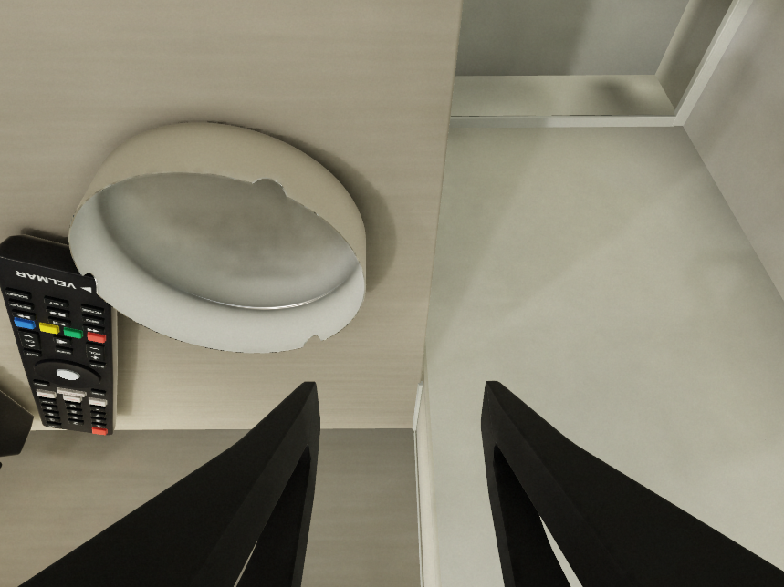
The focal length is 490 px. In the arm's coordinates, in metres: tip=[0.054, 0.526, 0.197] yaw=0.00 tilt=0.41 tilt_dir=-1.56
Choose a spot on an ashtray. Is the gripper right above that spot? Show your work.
Ashtray: at (251, 263)
Spot straight below the gripper: (395, 133)
Gap right in the image ≈ -0.068 m
Gap up in the image ≈ -0.068 m
Image right, in the arm's axes = (cos(yaw), sin(yaw)) = (cos(0.00), sin(0.00)) = (1.000, 0.000)
Image up, in the arm's axes = (-sin(yaw), cos(yaw)) = (0.000, 1.000)
Move = gap right × image right + gap up × image up = -0.068 × (1.000, 0.000) + (-0.068) × (0.000, 1.000) = (-0.068, -0.068) m
Goal = tip + move = (0.054, 0.526) + (-0.068, -0.068) = (-0.014, 0.458) m
Distance to move = √((-0.068)² + (-0.068)²) = 0.096 m
Lined up (within 0.02 m)? 0.096 ≥ 0.02, so no
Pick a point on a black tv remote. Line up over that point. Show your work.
Black tv remote: at (71, 350)
Spot straight below the gripper: (395, 133)
Gap right in the image ≈ -0.174 m
Gap up in the image ≈ -0.116 m
Image right, in the arm's axes = (cos(yaw), sin(yaw)) = (cos(0.00), sin(0.00)) = (1.000, 0.000)
Image up, in the arm's axes = (-sin(yaw), cos(yaw)) = (0.000, 1.000)
Move = gap right × image right + gap up × image up = -0.174 × (1.000, 0.000) + (-0.116) × (0.000, 1.000) = (-0.174, -0.116) m
Goal = tip + move = (0.054, 0.526) + (-0.174, -0.116) = (-0.120, 0.410) m
Distance to move = √((-0.174)² + (-0.116)²) = 0.209 m
Lined up before moving (within 0.02 m)? 0.209 ≥ 0.02, so no
